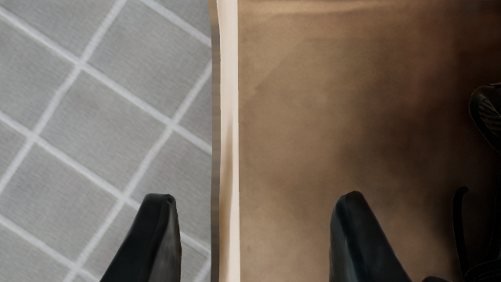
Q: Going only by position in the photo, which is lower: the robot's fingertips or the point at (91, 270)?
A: The point at (91, 270)
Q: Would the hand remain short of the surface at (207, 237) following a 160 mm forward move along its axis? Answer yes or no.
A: No
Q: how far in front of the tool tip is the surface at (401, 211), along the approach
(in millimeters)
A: 74 mm
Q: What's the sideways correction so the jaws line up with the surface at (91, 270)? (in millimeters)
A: 71 mm left
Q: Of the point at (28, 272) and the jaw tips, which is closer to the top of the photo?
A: The jaw tips
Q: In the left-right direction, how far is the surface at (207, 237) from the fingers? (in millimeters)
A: 20 mm left
